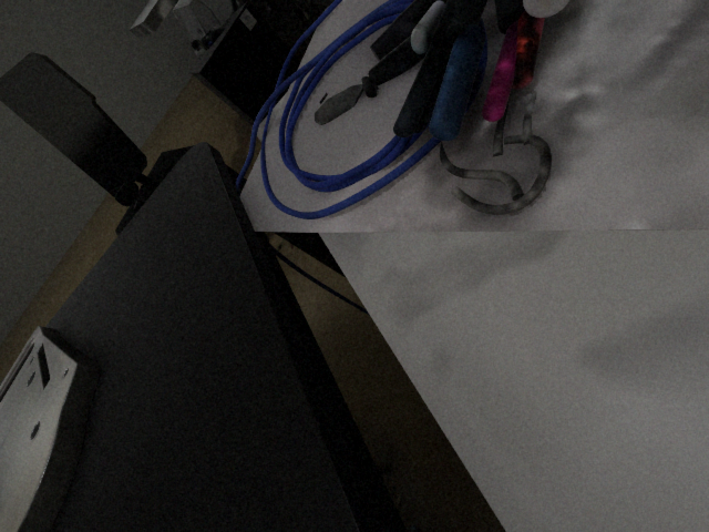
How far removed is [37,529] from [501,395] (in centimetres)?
32.4

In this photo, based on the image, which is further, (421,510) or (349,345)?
(349,345)

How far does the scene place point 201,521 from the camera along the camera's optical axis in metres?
0.156

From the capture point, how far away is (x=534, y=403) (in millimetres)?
116

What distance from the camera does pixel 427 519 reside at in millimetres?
740

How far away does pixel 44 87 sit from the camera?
1.029 meters

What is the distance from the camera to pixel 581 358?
114mm

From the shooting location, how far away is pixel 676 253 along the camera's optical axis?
11.0cm

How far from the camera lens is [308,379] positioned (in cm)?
16.1

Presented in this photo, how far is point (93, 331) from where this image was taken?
0.348 meters

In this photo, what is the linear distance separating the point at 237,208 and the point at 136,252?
177 millimetres

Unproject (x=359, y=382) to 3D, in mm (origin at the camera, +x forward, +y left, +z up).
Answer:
(982, -15, -352)

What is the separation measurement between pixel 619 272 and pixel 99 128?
1520mm

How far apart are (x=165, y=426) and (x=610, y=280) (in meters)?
0.247

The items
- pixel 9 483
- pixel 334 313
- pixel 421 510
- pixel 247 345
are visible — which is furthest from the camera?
pixel 334 313

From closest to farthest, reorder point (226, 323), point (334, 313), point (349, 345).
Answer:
1. point (226, 323)
2. point (349, 345)
3. point (334, 313)

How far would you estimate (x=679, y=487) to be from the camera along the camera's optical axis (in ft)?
0.295

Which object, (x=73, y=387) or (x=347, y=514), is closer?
(x=347, y=514)

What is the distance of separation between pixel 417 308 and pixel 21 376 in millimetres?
467

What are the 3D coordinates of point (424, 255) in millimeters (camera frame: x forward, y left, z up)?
(169, -36, 5)

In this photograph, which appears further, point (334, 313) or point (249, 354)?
point (334, 313)

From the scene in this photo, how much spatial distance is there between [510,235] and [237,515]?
0.573 feet

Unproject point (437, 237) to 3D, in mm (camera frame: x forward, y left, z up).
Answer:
(169, -43, 15)
